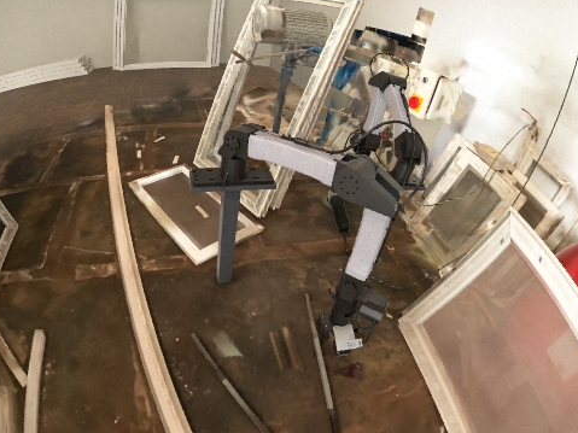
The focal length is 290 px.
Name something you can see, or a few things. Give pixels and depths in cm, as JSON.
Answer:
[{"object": "long light-tan bar", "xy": [159, 370], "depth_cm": 64.6}]

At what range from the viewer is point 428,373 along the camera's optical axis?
0.77m

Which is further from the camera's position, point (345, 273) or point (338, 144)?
point (338, 144)

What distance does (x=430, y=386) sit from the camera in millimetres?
758

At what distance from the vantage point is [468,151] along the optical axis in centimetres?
123.2

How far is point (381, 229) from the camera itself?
537 millimetres

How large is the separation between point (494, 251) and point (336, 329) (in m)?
0.53

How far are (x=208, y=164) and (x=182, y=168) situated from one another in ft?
0.44

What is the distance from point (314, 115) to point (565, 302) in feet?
3.57

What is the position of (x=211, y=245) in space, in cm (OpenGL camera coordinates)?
(-28.5, -10.6, -104.0)

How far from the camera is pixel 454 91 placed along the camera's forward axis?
117.9 cm

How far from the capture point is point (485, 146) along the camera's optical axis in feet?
3.88

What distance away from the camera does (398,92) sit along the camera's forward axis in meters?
0.88

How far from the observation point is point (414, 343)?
0.85m

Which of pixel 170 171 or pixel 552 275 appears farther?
pixel 170 171

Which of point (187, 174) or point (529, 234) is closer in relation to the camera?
point (529, 234)

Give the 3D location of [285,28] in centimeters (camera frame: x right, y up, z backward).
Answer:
(0.4, 75.4, -99.6)

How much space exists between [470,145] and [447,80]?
1.302 feet
